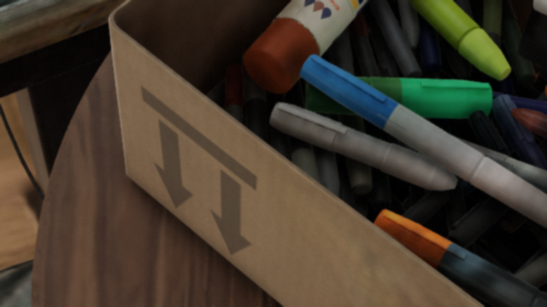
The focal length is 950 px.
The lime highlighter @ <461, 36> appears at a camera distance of 17.0 inches.
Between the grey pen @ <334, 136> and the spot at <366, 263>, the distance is 3.3 inches.
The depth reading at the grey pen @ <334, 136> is 15.6 inches.
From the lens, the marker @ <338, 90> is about 15.6 inches away.
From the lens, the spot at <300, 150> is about 15.9 inches away.
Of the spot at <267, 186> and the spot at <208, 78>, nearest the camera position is the spot at <267, 186>.
